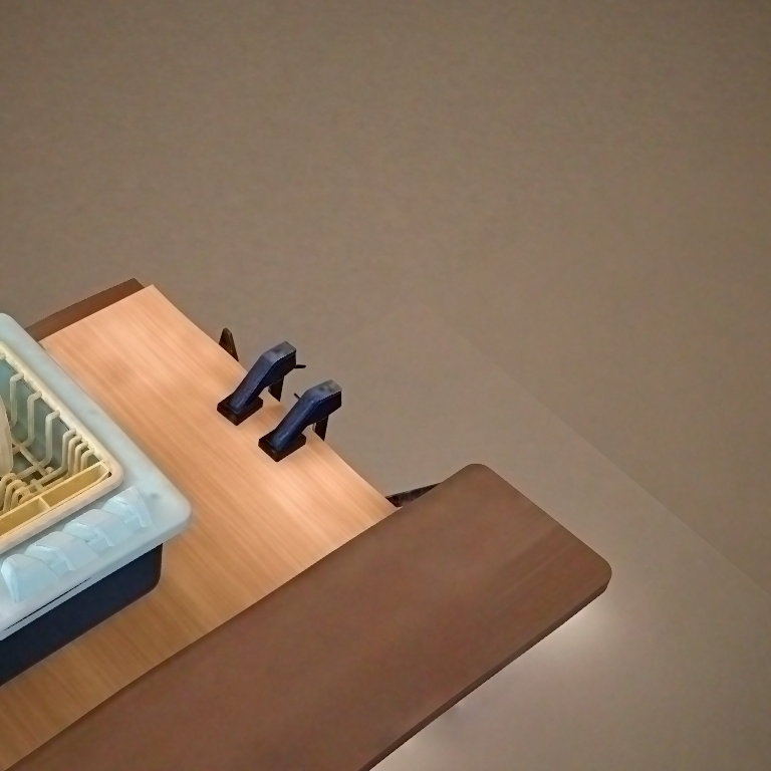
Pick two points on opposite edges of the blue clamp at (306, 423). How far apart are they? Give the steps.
Real size ≈ 8.3 cm
Endpoints: (273, 458), (341, 388)
Apparent size = sqrt((341 - 273)^2 + (458 - 388)^2) = 98 px
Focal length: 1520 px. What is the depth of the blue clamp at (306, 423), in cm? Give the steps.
Depth = focal length * real size / apparent size = 1520 * 8.3 / 98 = 128.7 cm
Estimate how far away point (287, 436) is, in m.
1.268
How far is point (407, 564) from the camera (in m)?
1.101
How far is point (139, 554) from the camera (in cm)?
110.3
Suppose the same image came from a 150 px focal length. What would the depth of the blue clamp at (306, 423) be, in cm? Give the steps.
Depth = focal length * real size / apparent size = 150 * 8.3 / 98 = 12.7 cm
